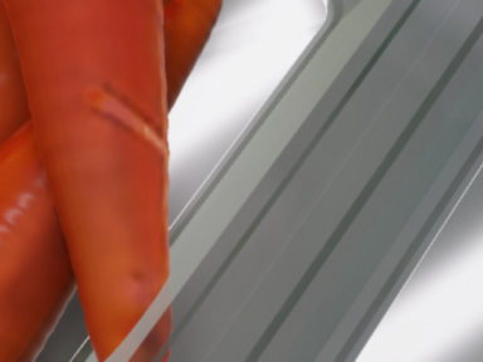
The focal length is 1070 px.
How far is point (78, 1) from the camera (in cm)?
24.9
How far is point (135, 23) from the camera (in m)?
0.25
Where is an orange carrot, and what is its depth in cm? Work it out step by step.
Pixel: (107, 152)
Edge pixels: (47, 182), (169, 153)
Span in the image = √((169 − 47)² + (182 − 153)²) = 125 px
Physical span ≈ 3.0 cm
Distance = focal length × physical span ÷ span in the image = 1070 × 3.0 ÷ 125 = 25.7 cm
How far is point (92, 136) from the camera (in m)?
0.25
